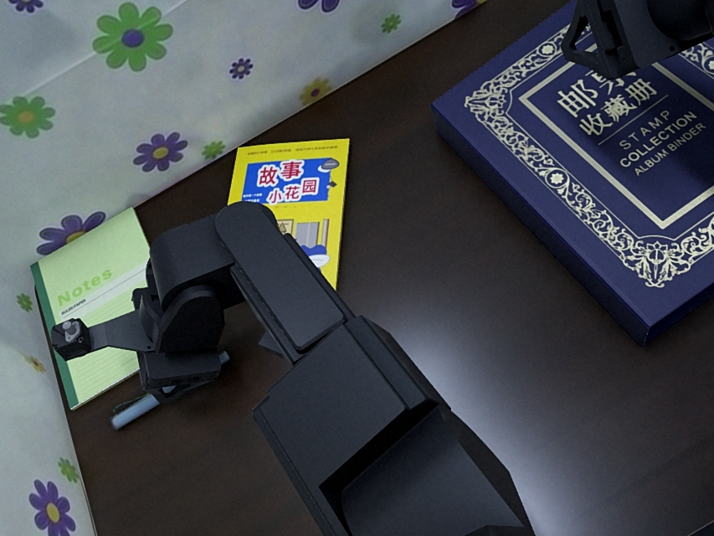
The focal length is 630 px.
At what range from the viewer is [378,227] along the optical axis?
2.278ft

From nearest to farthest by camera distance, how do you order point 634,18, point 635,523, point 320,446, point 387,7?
point 320,446, point 634,18, point 635,523, point 387,7

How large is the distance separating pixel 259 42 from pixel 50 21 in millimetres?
210

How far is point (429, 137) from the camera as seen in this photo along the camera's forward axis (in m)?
0.730

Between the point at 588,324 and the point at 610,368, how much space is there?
0.149ft

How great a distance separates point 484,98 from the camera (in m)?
0.666

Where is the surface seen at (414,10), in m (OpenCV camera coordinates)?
(0.069, -0.309, 0.756)

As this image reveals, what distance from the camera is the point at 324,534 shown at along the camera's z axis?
38.9 centimetres

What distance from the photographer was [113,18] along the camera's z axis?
56.7 centimetres

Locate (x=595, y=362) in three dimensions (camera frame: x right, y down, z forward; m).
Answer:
(0.217, 0.086, 0.577)

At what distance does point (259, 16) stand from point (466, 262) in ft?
1.091

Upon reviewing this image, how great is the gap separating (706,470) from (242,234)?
1.385 ft

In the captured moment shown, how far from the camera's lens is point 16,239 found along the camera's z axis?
73.6 cm

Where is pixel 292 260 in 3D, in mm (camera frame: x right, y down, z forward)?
(-49, -6, 474)

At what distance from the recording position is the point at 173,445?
2.100 feet

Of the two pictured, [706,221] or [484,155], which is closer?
[706,221]

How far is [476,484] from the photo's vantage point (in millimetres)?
352

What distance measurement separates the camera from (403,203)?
2.296 feet

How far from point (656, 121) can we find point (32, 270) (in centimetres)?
72.8

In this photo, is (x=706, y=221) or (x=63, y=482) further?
(x=63, y=482)

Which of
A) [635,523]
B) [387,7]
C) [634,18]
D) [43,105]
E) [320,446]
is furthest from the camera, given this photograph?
[387,7]

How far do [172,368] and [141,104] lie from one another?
0.948ft
